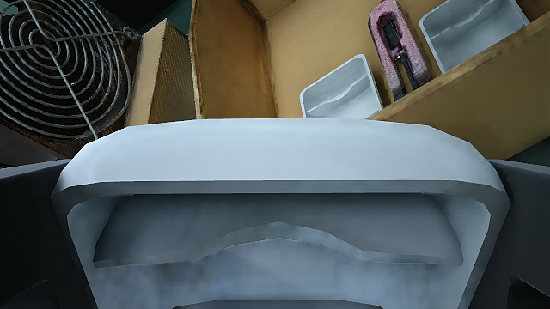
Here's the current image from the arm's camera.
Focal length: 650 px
what depth is the pink thread snips at [390, 38] at
Roughly is fine. Tell me briefly.
Its depth is about 35cm.
Please tell me the depth of the spot at [468, 210] as seen from the camera. Roughly is fine. Tell me briefly.
Depth: 7cm.
Guess how far the spot at [285, 4] is from the lens. Roughly is fine. Tell me briefly.
About 43cm.
